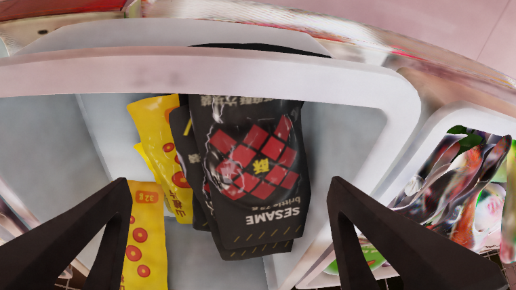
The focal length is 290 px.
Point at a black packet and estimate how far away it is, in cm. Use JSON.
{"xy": [274, 160], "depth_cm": 20.3}
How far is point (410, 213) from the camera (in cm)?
18.5
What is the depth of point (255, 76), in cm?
10.6
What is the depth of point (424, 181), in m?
0.155
